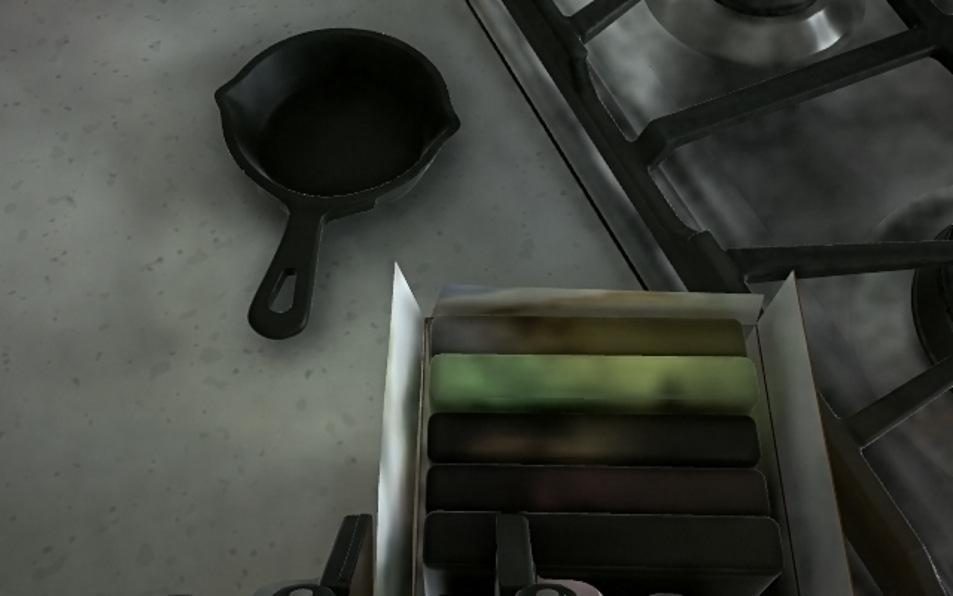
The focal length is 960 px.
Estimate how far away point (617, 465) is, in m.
0.229
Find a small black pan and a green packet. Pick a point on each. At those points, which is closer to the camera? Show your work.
Small black pan: pixel (304, 139), depth: about 41.1 cm
Green packet: pixel (447, 382), depth: about 23.1 cm
Comparison: 23.1 < 41.1
Closer: green packet
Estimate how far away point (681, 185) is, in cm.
43.8
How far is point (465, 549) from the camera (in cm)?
21.1
